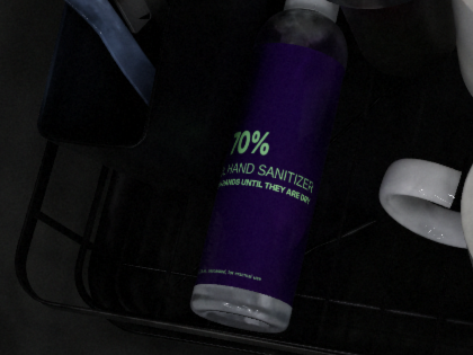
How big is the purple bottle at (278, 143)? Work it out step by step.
True span ≈ 15.6 cm
Edges: (236, 327), (309, 11)
Span in pixels = √((309 − 236)² + (327 − 11)²) = 324 px
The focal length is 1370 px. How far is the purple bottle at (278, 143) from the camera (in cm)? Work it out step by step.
Depth = focal length × true span ÷ span in pixels = 1370 × 15.6 ÷ 324 = 66.0 cm
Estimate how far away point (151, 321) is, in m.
0.587
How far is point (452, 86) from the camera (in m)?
0.721
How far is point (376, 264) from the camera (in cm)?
69.3
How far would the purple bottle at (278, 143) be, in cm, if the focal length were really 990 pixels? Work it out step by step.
Depth = focal length × true span ÷ span in pixels = 990 × 15.6 ÷ 324 = 47.7 cm
